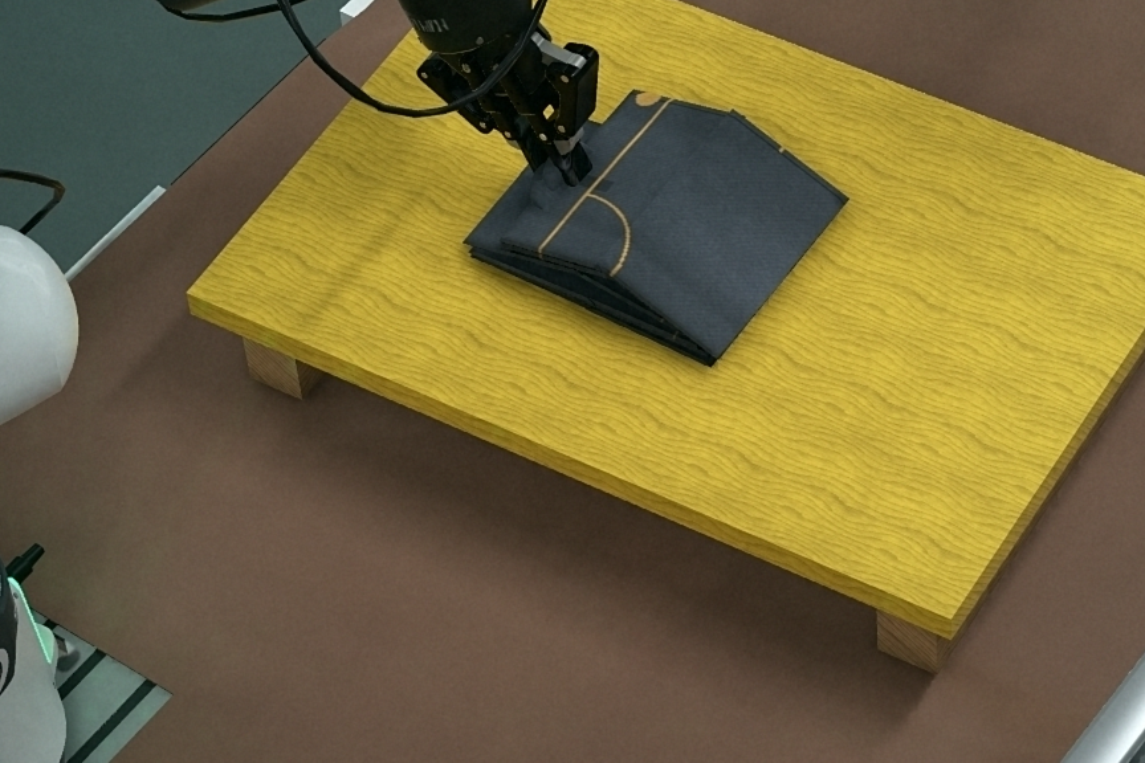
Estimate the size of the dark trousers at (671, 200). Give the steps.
True size ≈ 15.9 cm
Edge pixels: (584, 308), (741, 115)
Size in pixels = √((741 − 584)² + (308 − 115)²) = 249 px
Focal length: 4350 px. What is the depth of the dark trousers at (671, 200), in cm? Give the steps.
Depth = focal length × true size ÷ size in pixels = 4350 × 15.9 ÷ 249 = 277.8 cm
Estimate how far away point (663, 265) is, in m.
2.626
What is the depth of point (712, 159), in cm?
267.3
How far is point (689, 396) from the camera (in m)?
2.605
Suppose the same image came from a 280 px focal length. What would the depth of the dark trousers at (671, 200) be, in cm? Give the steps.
Depth = focal length × true size ÷ size in pixels = 280 × 15.9 ÷ 249 = 17.9 cm
